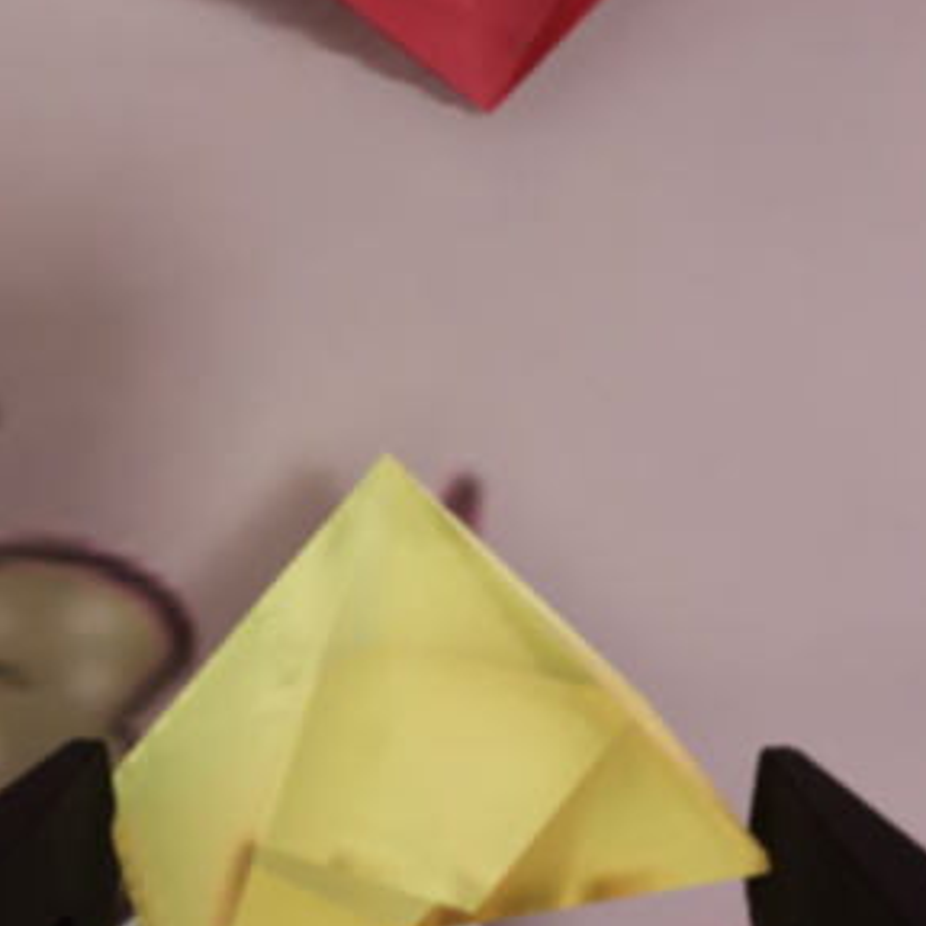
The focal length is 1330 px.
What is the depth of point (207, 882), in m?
0.101
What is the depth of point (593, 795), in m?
0.127
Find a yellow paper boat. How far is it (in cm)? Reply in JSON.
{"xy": [345, 766], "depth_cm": 11.4}
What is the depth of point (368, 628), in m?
0.118
